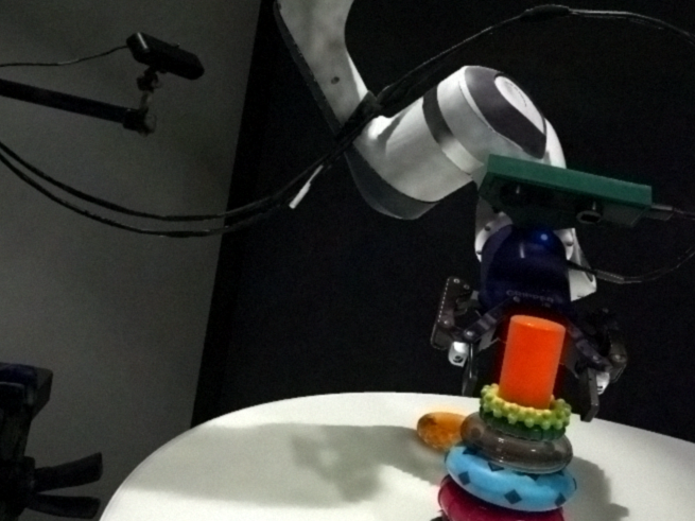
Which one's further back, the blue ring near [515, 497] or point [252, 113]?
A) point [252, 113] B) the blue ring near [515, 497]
A
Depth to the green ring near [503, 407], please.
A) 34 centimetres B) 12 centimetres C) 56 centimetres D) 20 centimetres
C
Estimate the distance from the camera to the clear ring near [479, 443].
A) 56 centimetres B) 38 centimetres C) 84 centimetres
A
